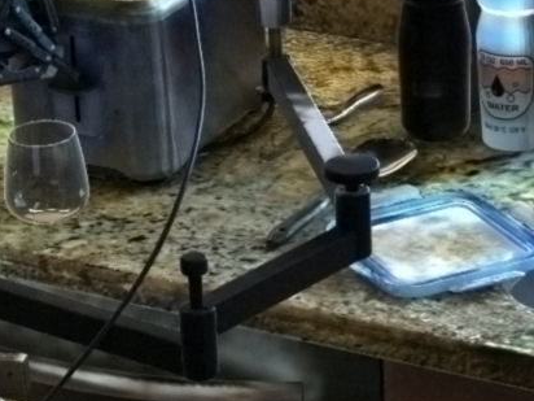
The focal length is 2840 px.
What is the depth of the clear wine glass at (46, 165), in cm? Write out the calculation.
Actual span ≈ 10.8 cm
Edges: (46, 119), (46, 224)
Apparent span = 224 − 119 = 105 px
Distance = focal length × actual span / apparent span = 2840 × 10.8 / 105 = 292.1 cm
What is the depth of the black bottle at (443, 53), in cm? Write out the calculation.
Actual span ≈ 7.3 cm
Edges: (397, 53), (470, 53)
Apparent span = 470 − 397 = 73 px
Distance = focal length × actual span / apparent span = 2840 × 7.3 / 73 = 284.0 cm
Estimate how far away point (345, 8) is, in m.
3.185
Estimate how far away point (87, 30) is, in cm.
279.9
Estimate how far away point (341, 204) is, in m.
2.121
